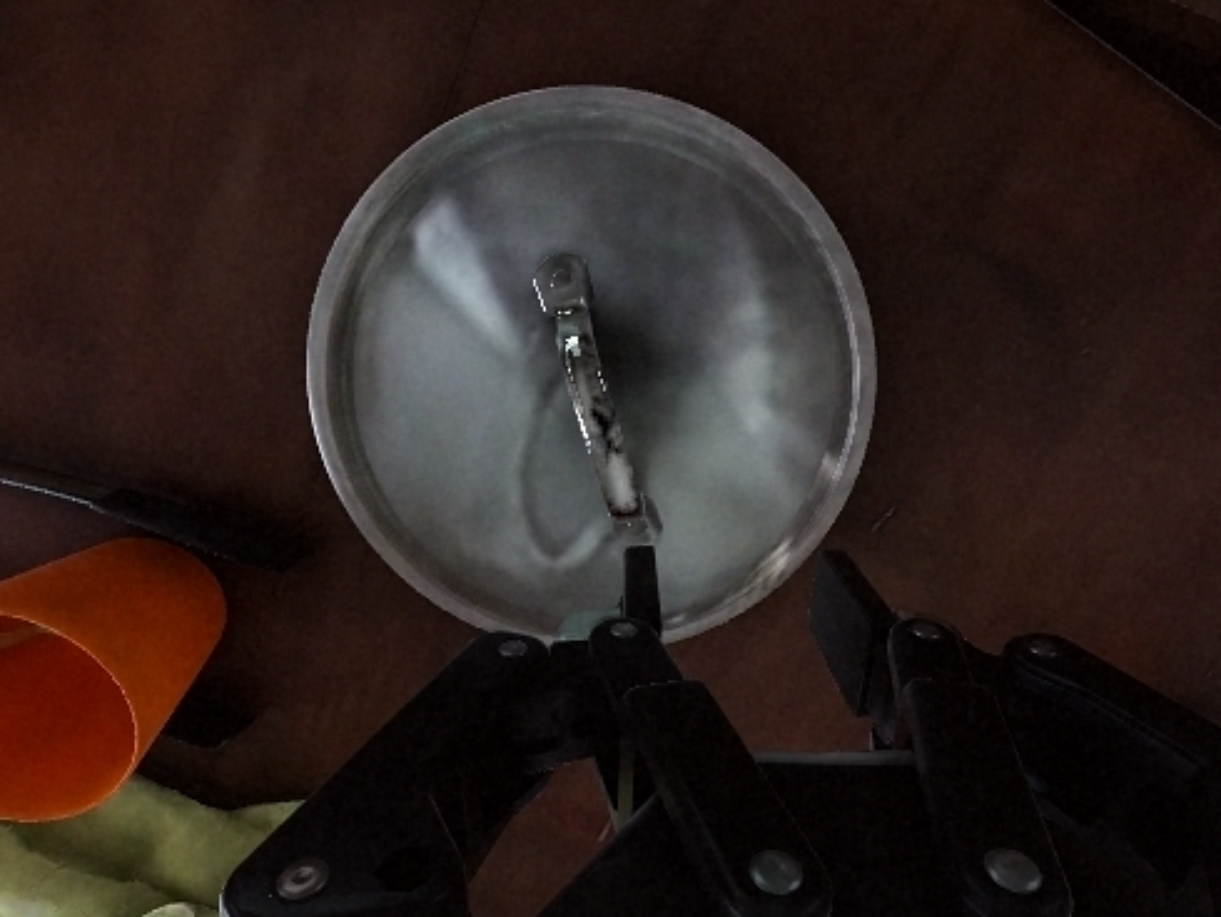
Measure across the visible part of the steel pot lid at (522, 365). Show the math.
Actual size ≈ 19.0 cm
Edges: (307, 365), (877, 365)
Apparent size = 877 − 307 = 570 px
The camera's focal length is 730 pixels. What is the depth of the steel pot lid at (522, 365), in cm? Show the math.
Depth = focal length × actual size ÷ apparent size = 730 × 19.0 ÷ 570 = 24.3 cm
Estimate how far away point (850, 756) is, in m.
0.102
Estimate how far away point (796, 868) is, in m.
0.074
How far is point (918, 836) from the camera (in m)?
0.087
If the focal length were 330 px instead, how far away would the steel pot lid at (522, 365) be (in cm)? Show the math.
Depth = focal length × actual size ÷ apparent size = 330 × 19.0 ÷ 570 = 11.0 cm
